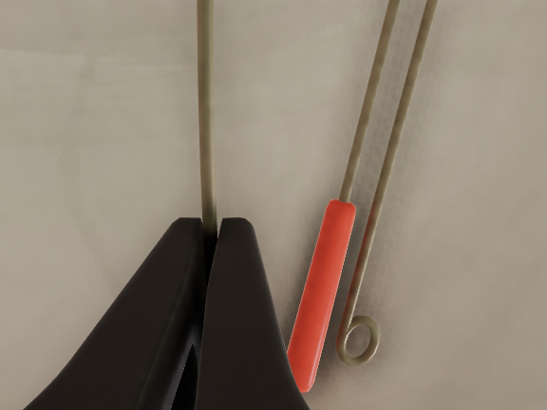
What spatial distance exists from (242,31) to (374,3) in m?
0.025

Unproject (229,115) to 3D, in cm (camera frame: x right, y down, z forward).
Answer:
(-0.8, -1.6, 15.1)

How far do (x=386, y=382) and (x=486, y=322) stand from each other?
0.067ft

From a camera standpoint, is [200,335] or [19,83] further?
[19,83]

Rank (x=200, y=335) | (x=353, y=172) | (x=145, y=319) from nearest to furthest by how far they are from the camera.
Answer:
(x=145, y=319), (x=200, y=335), (x=353, y=172)

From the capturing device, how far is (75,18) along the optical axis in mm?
142

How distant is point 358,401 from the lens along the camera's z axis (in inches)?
5.60

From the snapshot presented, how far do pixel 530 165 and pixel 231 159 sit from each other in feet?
0.176

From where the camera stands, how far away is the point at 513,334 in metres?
0.143

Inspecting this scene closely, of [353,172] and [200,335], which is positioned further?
[353,172]

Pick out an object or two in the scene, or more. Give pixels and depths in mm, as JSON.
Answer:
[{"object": "red tipped bent wire", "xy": [341, 219], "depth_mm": 130}, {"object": "bent metal wire", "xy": [205, 93], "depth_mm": 86}]

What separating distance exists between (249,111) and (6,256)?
0.049m

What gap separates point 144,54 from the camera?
147mm

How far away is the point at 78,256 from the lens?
5.57 inches

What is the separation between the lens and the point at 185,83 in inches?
5.89

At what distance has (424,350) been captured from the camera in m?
0.144

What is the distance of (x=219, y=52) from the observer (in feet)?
0.492

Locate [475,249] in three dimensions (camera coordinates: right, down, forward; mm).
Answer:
(36, 8, 147)
